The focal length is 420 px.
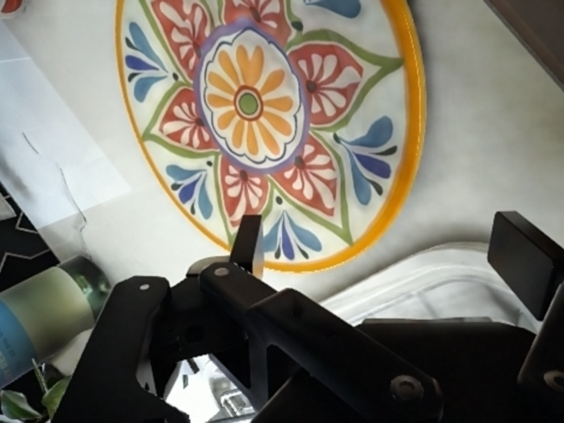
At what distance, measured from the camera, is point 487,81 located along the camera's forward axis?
0.21m

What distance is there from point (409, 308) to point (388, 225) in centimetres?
6.5

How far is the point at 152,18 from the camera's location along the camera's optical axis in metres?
0.32

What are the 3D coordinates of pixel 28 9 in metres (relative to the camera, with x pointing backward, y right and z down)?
(-0.434, -0.255, -0.203)

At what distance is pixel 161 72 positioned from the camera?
1.111 ft

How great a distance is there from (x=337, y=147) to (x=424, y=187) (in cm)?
6.0

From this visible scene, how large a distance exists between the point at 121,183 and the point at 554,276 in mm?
427

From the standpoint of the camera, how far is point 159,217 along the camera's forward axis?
44.3 cm

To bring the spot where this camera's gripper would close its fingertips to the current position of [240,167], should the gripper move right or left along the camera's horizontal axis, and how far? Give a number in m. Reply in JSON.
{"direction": "left", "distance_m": 0.068}

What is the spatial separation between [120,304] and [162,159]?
0.29m

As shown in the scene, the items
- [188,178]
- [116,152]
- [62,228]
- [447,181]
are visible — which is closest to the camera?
[447,181]

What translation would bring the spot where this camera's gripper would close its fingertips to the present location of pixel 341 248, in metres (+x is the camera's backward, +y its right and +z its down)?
(-0.119, 0.005, 0.021)

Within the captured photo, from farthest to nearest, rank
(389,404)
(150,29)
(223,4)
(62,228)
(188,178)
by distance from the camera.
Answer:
(62,228)
(188,178)
(150,29)
(223,4)
(389,404)

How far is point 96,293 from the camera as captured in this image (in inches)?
22.13

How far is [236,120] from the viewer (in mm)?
315

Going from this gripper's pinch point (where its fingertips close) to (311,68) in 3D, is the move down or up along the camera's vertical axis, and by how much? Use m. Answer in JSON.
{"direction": "up", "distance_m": 0.092}

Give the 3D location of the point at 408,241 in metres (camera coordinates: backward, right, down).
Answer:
(-0.272, 0.082, 0.020)

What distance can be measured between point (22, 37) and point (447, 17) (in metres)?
0.45

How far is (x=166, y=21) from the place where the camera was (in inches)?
12.33

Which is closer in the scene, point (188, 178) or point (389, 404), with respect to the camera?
point (389, 404)

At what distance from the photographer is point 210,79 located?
0.31 meters

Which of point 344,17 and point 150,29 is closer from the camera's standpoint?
point 344,17

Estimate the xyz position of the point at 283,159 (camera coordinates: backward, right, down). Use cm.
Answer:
(-30.2, 0.1, -3.7)

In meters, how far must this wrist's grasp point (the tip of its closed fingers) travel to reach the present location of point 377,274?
0.11

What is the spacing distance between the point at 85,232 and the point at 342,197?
41.9 centimetres

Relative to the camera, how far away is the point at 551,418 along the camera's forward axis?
0.211 feet

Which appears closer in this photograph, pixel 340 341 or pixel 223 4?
pixel 340 341
